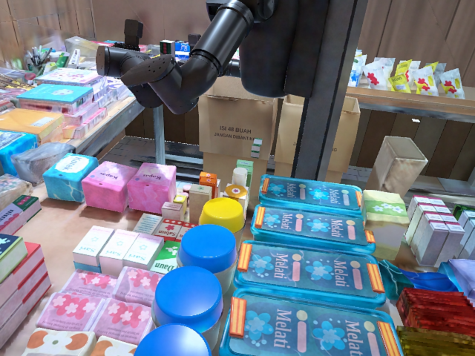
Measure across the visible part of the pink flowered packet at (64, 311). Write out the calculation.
Real size ≈ 9.2 cm
Opposite edges: (43, 309), (97, 316)
Size in pixels = √((97 − 43)² + (316 − 309)²) = 54 px
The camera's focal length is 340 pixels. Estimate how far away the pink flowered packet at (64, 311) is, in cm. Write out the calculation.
Distance from the camera = focal length × real size ÷ size in pixels = 340 × 9.2 ÷ 54 = 57.9 cm
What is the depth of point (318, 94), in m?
1.03
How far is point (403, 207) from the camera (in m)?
0.77
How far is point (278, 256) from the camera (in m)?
0.68
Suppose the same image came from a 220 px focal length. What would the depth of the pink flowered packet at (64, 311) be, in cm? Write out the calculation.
Distance from the camera = focal length × real size ÷ size in pixels = 220 × 9.2 ÷ 54 = 37.5 cm
